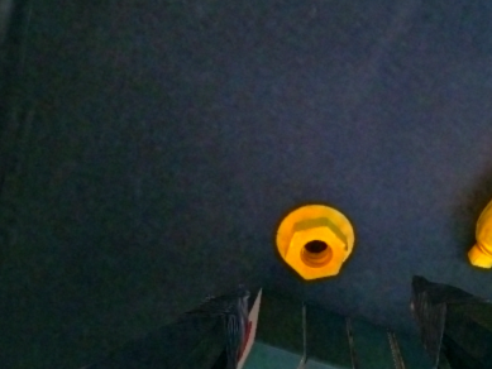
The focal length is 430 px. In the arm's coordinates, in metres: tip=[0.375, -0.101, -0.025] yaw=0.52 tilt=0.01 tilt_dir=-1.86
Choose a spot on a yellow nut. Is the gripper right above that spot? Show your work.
Yellow nut: at (332, 224)
Where the gripper would land: (324, 241)
Error right in the image ≈ 0.004 m
Error up in the image ≈ 0.005 m
Image right, in the arm's axes = (cos(yaw), sin(yaw)) = (cos(0.52), sin(0.52)) = (0.868, 0.497)
Image up, in the arm's axes = (-sin(yaw), cos(yaw)) = (-0.497, 0.868)
Move = error right × image right + error up × image up = 0.004 × (0.868, 0.497) + 0.005 × (-0.497, 0.868) = (0.001, 0.006) m
New position = tip + move = (0.375, -0.101) + (0.001, 0.006) = (0.376, -0.095) m
Length of the move = √(0.001² + 0.006²) = 0.006 m
Lined up (within 0.02 m)? 0.006 < 0.02, so yes
